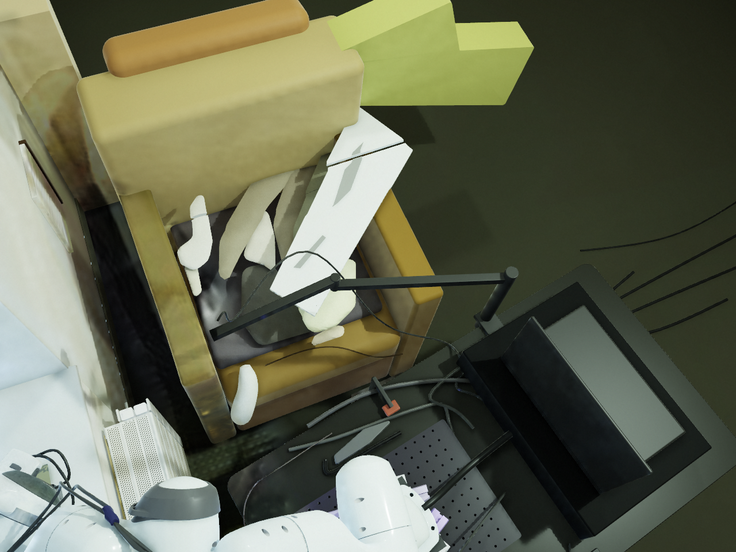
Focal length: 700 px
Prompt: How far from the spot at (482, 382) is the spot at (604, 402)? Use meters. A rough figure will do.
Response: 0.3

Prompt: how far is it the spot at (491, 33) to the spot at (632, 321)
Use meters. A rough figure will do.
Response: 1.0

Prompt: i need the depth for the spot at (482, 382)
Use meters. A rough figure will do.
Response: 1.6

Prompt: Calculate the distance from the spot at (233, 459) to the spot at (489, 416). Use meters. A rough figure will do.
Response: 1.0

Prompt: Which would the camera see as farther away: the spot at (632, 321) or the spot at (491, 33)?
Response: spot at (491, 33)

